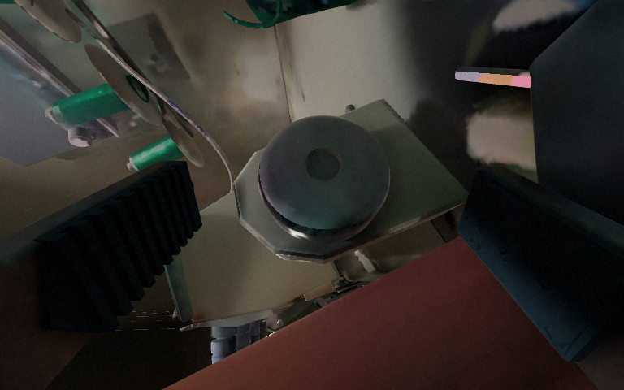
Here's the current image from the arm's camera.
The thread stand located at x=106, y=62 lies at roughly 30 centimetres from the camera.
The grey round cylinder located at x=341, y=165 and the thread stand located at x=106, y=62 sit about 36 centimetres from each other.
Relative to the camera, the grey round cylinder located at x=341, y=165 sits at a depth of 13 centimetres.
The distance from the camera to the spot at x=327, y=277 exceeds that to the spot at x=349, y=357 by 12 centimetres.
